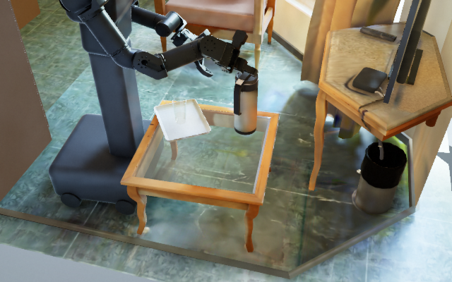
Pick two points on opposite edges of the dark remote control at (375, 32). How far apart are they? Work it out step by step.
Physical size ≈ 18.0 cm
Opposite edges: (360, 28), (396, 39)
Size in pixels = √((396 − 360)² + (39 − 28)²) = 38 px
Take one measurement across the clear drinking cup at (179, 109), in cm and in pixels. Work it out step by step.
Physical size ≈ 13.3 cm
Opposite edges: (179, 97), (179, 124)
Size in pixels = 124 − 97 = 27 px
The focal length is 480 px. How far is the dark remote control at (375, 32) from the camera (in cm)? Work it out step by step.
Distance = focal length × physical size ÷ size in pixels = 480 × 18.0 ÷ 38 = 227.4 cm
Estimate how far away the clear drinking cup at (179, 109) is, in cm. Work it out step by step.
Distance = focal length × physical size ÷ size in pixels = 480 × 13.3 ÷ 27 = 236.4 cm
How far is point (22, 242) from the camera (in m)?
2.273
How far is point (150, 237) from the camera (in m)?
2.291
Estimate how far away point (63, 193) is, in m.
2.367
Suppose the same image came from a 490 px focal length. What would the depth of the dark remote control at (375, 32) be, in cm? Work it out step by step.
Distance = focal length × physical size ÷ size in pixels = 490 × 18.0 ÷ 38 = 232.1 cm
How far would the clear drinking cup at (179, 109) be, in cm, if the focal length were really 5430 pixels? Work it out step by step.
Distance = focal length × physical size ÷ size in pixels = 5430 × 13.3 ÷ 27 = 2674.8 cm
